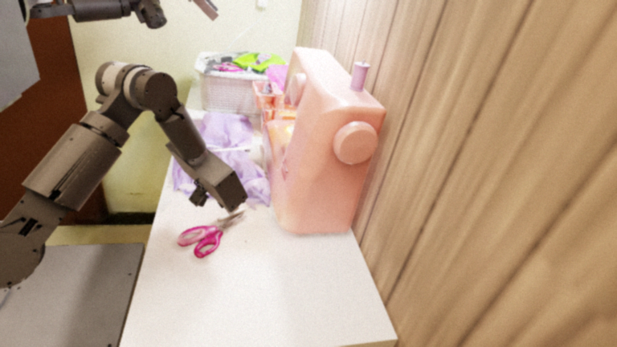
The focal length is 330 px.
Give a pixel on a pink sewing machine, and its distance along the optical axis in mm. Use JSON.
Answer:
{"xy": [303, 165], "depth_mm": 619}

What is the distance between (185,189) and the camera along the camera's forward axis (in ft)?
2.513

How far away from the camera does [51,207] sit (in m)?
0.398

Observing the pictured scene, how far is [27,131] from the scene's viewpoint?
135.9cm

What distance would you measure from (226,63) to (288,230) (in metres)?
0.735

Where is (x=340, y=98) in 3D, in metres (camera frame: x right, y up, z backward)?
(0.056, 0.132, -0.574)

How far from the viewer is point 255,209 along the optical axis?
753 millimetres

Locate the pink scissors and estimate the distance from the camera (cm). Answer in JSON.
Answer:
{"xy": [211, 238], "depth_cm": 64.8}

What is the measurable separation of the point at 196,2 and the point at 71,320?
991 mm

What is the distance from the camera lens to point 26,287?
40.52 inches

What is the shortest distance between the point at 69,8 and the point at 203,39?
48.5 centimetres

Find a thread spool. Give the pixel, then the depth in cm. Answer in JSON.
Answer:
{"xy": [360, 71], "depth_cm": 60.2}

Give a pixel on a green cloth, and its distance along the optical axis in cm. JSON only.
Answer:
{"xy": [248, 60], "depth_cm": 117.0}

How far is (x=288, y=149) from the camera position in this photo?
0.703 meters

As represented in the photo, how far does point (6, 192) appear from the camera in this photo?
4.892 ft

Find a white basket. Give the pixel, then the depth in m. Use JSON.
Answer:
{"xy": [260, 76], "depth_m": 1.084}

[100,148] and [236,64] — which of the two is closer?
[100,148]

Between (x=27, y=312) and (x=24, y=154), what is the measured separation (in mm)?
772

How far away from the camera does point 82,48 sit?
4.080 feet

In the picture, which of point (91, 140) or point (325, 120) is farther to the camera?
point (325, 120)

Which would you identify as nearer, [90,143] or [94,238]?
[90,143]

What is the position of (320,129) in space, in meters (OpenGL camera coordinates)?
(0.022, 0.077, -0.576)
